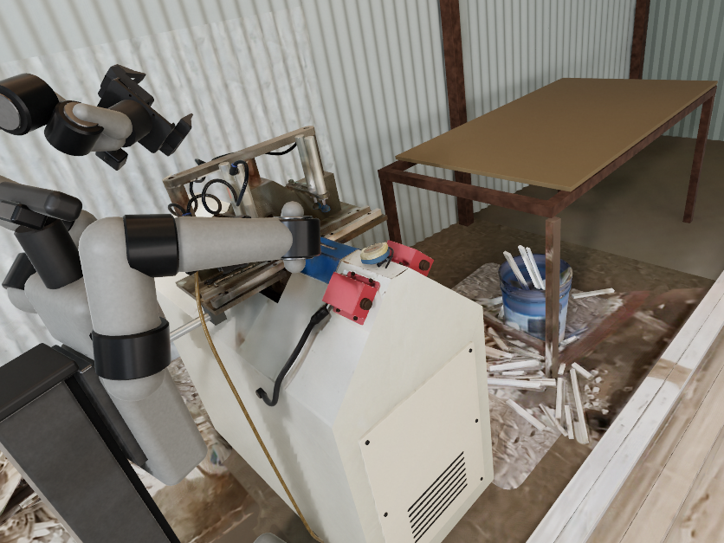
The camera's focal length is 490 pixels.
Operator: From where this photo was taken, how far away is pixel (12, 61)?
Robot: Approx. 1.89 m
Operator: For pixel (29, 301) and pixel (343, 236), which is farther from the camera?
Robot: Pixel (343, 236)
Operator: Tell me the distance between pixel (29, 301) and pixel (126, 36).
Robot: Approx. 1.64 m
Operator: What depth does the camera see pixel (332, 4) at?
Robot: Approx. 2.50 m
